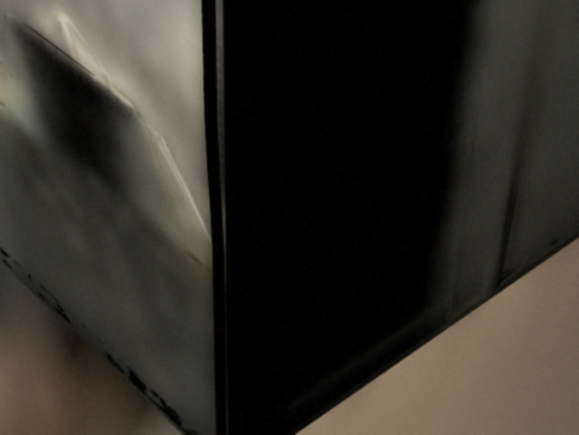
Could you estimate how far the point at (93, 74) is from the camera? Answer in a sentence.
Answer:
The camera sees the point at (93, 74) at a depth of 3.95 m.
